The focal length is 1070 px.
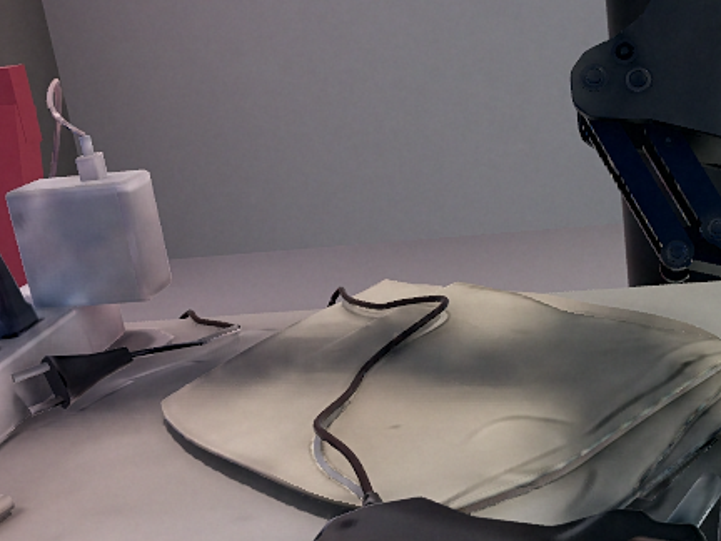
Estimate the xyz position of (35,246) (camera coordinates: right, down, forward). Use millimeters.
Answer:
(-151, -11, 514)

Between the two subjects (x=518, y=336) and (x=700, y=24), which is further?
(x=518, y=336)

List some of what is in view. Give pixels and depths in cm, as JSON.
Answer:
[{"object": "glue gun cable", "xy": [351, 455], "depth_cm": 34.0}]

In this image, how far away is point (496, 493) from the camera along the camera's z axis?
329 mm

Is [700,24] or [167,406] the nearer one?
[700,24]

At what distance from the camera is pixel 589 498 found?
1.059 ft

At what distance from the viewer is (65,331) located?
507 mm

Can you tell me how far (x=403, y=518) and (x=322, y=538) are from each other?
2.3cm

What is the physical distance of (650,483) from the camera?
12.81 inches

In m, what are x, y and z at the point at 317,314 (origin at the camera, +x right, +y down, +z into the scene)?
(-0.021, 0.022, 0.532)

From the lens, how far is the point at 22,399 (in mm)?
467

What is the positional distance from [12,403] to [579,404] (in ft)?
0.781

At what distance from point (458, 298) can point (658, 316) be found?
91mm

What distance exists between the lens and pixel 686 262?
233mm

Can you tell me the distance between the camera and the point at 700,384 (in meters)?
0.384

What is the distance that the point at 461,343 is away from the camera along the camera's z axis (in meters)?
0.439

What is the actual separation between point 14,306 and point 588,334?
0.253 m

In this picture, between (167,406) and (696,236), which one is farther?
(167,406)
